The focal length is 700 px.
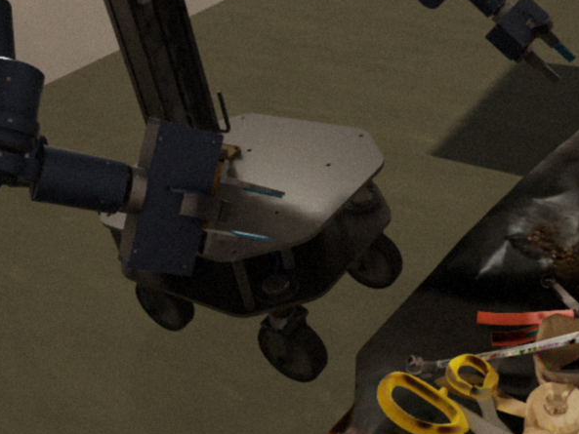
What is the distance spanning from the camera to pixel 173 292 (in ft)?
4.94

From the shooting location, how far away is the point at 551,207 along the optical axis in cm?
101.4

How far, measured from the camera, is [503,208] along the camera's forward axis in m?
1.04

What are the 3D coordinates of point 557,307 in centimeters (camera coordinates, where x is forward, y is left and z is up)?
(84.4, -32.5, -11.0)

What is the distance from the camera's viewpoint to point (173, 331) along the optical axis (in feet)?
5.84

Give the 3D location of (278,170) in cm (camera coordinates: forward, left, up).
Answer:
(156.6, 2.4, 10.5)

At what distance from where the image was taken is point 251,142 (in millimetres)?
1706

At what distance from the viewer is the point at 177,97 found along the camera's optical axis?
1569 millimetres

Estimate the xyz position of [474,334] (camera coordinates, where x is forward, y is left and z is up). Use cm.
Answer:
(83.5, -22.1, -14.0)

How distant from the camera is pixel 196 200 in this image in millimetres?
764

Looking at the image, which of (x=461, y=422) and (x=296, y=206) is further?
(x=296, y=206)

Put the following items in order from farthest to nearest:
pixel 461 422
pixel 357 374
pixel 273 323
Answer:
pixel 273 323 → pixel 357 374 → pixel 461 422

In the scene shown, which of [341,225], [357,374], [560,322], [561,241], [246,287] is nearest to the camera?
[560,322]

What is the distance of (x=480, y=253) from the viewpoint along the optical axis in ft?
3.14

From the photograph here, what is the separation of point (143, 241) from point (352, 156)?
87.5 centimetres

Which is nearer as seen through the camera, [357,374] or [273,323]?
[357,374]

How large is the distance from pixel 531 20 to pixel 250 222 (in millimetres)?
717

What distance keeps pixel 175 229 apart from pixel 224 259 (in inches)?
22.47

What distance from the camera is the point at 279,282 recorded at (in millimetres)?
1431

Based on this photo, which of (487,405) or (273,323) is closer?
(487,405)

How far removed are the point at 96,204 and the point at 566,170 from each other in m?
0.73

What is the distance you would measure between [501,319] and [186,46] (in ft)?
3.23

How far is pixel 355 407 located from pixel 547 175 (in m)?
0.52
